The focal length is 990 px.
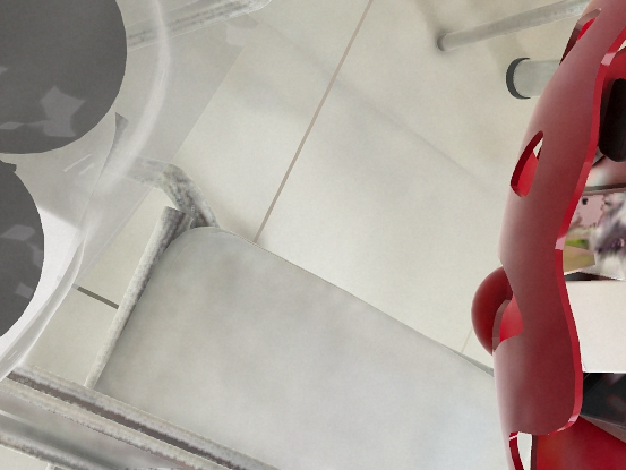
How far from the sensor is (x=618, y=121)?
13.83 inches

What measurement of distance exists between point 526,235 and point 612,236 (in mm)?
121

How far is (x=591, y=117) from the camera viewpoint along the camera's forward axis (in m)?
0.233

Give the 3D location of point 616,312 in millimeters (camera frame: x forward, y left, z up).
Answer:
(345, -106, -27)

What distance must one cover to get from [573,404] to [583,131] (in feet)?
0.210

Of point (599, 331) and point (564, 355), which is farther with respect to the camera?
point (599, 331)

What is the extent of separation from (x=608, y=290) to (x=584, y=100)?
0.124 meters

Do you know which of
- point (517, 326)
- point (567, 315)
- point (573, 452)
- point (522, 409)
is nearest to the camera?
point (567, 315)

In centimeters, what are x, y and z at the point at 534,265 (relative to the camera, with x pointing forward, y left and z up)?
(24.2, -5.4, -0.7)

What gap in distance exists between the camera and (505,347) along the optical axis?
0.260 m

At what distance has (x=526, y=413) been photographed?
247 mm

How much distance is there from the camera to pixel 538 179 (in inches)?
9.81

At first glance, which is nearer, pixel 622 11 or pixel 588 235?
pixel 622 11

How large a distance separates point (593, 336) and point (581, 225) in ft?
0.127

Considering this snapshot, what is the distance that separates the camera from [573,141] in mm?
237

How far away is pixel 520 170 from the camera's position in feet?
0.923

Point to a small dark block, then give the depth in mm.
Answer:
(622, 137), 351 mm

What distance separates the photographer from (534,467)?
33.1 cm
